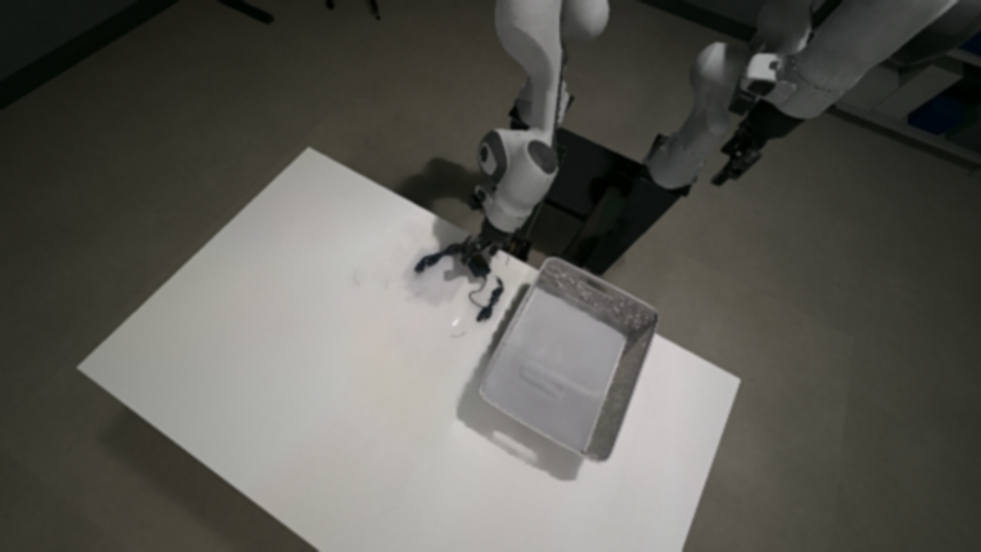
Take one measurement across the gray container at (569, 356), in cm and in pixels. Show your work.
Physical size ≈ 30.4 cm
Opposite edges: (508, 326), (636, 390)
Size in pixels = √((636 - 508)² + (390 - 326)²) = 143 px
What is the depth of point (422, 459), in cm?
70.4
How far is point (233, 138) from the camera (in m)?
1.922
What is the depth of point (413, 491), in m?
0.681
